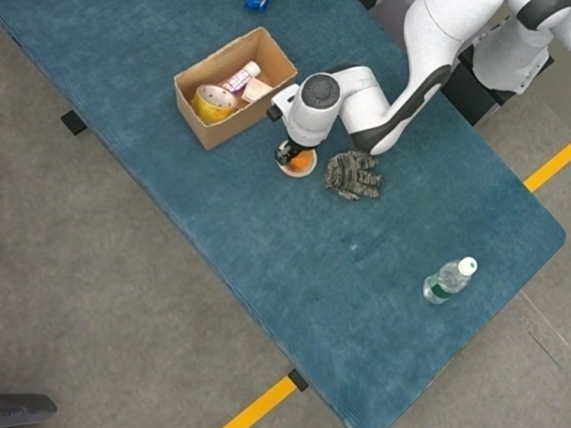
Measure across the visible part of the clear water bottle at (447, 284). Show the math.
Physical span ≈ 6.1 cm
Opposite edges: (437, 270), (454, 293)
Span in pixels = √((454 - 437)² + (293 - 270)²) = 29 px
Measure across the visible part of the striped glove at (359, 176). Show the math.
Physical span ≈ 13.9 cm
Opposite edges: (327, 167), (383, 184)
Span in pixels = √((383 - 327)² + (184 - 167)²) = 59 px
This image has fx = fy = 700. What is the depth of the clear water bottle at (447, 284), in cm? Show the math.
Distance from the camera = focal length × physical span / span in pixels = 700 × 6.1 / 29 = 147.2 cm
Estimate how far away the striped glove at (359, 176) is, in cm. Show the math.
Distance from the camera = focal length × physical span / span in pixels = 700 × 13.9 / 59 = 164.9 cm
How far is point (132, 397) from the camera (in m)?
2.073
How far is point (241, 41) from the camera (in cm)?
151.2
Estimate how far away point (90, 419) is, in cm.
202.9
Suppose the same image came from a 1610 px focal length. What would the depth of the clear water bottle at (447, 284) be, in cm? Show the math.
Distance from the camera = focal length × physical span / span in pixels = 1610 × 6.1 / 29 = 338.7 cm
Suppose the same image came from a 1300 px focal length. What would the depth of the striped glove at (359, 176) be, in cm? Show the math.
Distance from the camera = focal length × physical span / span in pixels = 1300 × 13.9 / 59 = 306.3 cm
